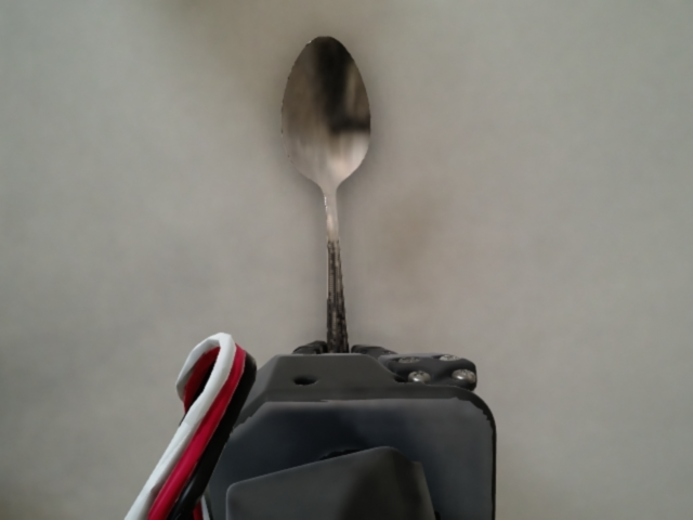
[INFO] distant one of the spot at pixel (290, 192), the silver spoon at pixel (319, 109): the spot at pixel (290, 192)
[INFO] depth separation the spot at pixel (430, 413) to the spot at pixel (373, 4): 0.10 meters
[INFO] estimated 3D distance, the silver spoon at pixel (319, 109) to the spot at pixel (541, 317): 0.13 meters
[INFO] dist the spot at pixel (290, 192) to the spot at pixel (287, 27): 0.07 meters
[INFO] depth of the spot at pixel (537, 124): 0.21 meters
[INFO] the spot at pixel (430, 413) → the spot at pixel (537, 124) length: 0.15 meters
